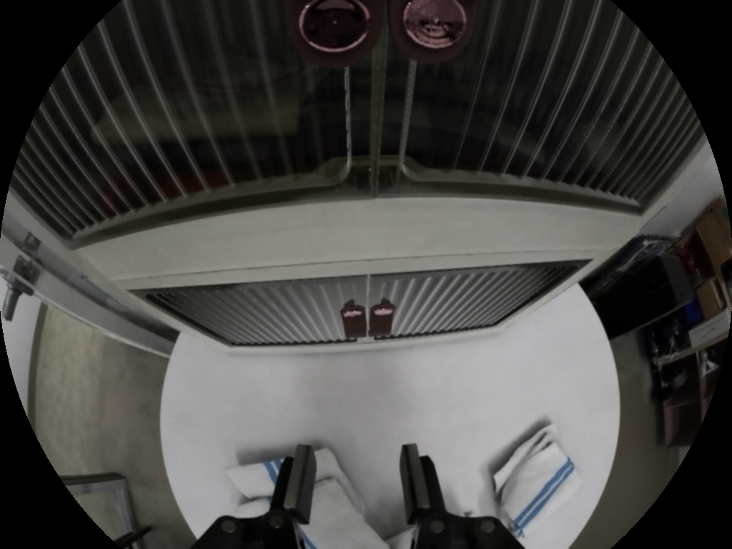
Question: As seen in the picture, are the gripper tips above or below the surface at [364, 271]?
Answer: In the picture, the gripper tips are below the surface at [364, 271].

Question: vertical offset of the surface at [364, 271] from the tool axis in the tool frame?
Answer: You'd move 7 centimetres up.

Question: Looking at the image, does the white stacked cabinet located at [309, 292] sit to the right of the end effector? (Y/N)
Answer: N

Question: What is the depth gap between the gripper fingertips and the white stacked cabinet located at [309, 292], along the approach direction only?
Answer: 9 centimetres more.

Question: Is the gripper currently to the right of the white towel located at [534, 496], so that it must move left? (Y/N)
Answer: N

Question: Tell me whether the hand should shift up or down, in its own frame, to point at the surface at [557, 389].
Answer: It's down in the gripper's frame.

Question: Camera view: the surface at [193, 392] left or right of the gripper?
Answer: I'm going with left.

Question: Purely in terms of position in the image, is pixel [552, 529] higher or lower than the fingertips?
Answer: In the image, pixel [552, 529] appears lower than the fingertips.

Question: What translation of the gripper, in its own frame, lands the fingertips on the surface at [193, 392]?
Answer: Go 29 centimetres left, 17 centimetres down and 19 centimetres forward.

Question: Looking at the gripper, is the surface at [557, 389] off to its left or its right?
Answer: Going by the photo, right.

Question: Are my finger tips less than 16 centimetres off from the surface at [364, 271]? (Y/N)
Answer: Y

